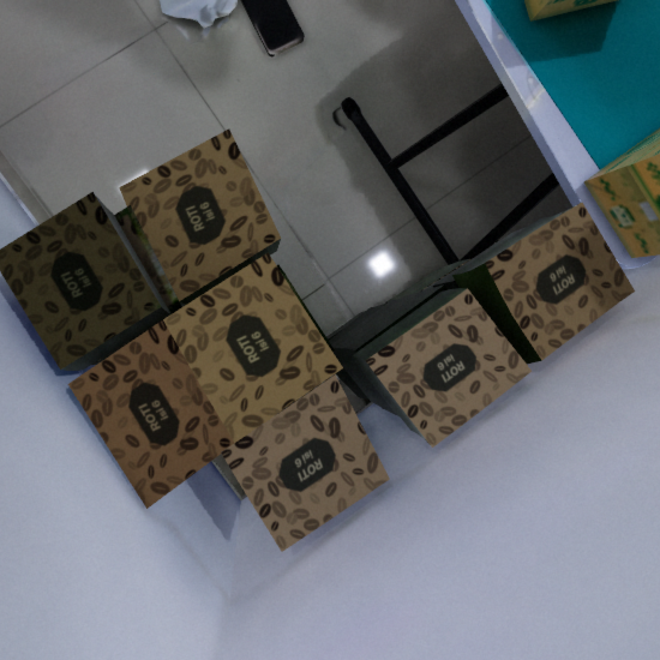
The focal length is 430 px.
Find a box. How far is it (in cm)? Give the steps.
Location: (539, 303)
Edge pixels: (514, 235), (578, 333)
Size in the image = √((578 - 514)² + (333 - 235)²) = 117 px
Actual size ≈ 13.6 cm
Distance = focal length · actual size / size in the image = 430 · 13.6 / 117 = 50.0 cm
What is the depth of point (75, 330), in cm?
42.3
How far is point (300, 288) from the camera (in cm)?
87.0
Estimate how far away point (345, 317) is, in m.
0.879
